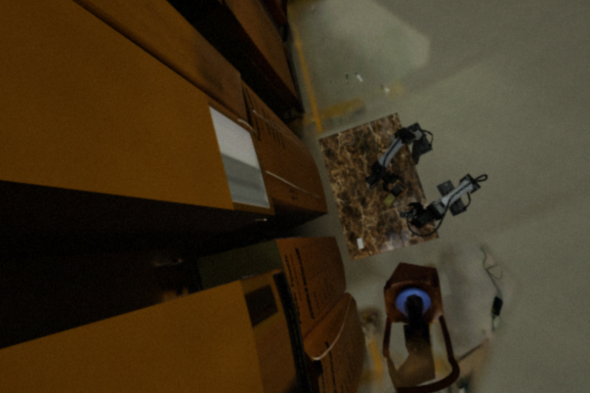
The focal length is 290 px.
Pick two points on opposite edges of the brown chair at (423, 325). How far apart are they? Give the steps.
Real size ≈ 45.2 cm
Opposite edges: (384, 334), (445, 321)
Size in pixels = √((445 - 384)² + (334 - 321)²) = 62 px
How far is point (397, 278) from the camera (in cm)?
221.2
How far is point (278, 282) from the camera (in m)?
1.337
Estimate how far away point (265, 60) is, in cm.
220.3
